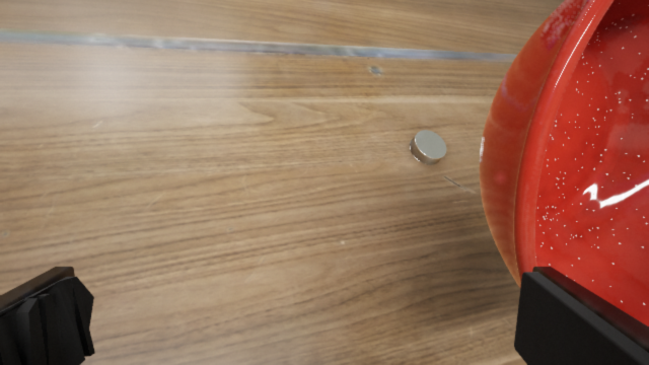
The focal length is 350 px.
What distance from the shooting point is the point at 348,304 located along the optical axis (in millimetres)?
277

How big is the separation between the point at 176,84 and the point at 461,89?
0.347 meters

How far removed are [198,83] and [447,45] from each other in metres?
0.355

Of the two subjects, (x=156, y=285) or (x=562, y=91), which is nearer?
(x=562, y=91)

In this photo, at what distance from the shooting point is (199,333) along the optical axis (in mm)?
239

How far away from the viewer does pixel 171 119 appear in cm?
31.8

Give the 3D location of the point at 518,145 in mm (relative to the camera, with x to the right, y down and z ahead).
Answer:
(56, -11, 100)

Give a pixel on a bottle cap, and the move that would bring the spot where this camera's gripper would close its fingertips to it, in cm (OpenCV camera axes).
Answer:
[424,144], offset (11.1, -6.9, 29.2)

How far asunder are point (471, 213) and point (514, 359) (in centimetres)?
13.4

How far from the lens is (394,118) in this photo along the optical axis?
397 millimetres

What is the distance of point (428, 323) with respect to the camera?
28.6 centimetres

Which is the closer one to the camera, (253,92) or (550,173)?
(550,173)

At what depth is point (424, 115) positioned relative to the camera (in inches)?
16.24

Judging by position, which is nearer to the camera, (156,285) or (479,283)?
(156,285)

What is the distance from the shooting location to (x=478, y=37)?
0.535m

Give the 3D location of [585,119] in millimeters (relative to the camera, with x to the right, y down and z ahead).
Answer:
(133, -32, 176)

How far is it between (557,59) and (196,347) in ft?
0.825

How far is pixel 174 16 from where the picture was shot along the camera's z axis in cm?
38.3
